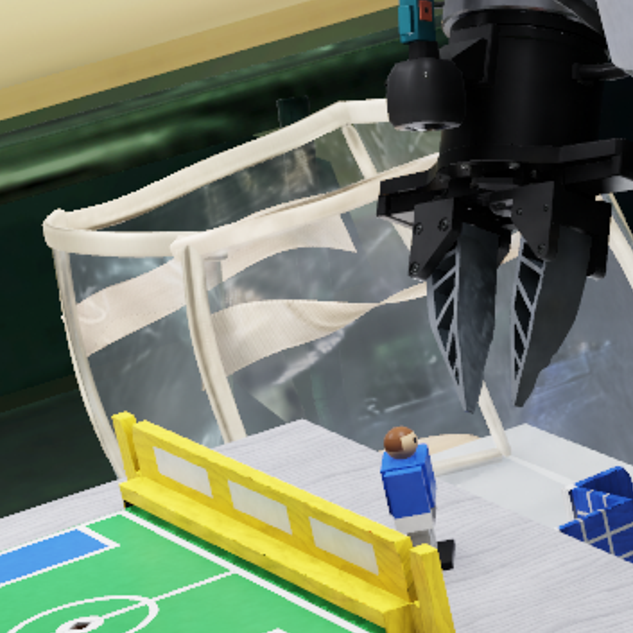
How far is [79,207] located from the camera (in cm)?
295.7

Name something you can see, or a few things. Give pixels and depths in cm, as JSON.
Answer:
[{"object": "blue goal", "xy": [599, 499], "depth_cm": 173.9}, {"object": "blue keeper", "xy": [413, 502], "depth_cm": 140.2}, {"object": "side board", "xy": [359, 556], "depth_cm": 135.5}]

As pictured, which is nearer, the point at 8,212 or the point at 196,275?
the point at 196,275

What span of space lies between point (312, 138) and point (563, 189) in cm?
35.3

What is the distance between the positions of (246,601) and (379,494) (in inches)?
5.34

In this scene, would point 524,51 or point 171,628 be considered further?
point 524,51

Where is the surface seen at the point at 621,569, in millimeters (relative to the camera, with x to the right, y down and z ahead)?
(104, 86, 1371)

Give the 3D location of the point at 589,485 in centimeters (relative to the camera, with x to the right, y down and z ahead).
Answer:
(11.9, 7.4, 176.1)

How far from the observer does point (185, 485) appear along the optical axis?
149.7cm

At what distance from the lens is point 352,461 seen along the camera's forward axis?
5.136ft

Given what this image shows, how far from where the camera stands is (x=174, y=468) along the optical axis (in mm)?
1503

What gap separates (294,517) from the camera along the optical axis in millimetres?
1401

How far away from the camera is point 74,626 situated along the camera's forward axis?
1.41 meters

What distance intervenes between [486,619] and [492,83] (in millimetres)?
377

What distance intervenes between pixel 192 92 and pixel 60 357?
22.6 centimetres

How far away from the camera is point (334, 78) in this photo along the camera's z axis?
115.70 inches

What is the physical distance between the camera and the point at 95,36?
10.043 feet

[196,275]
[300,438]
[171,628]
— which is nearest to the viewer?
[171,628]
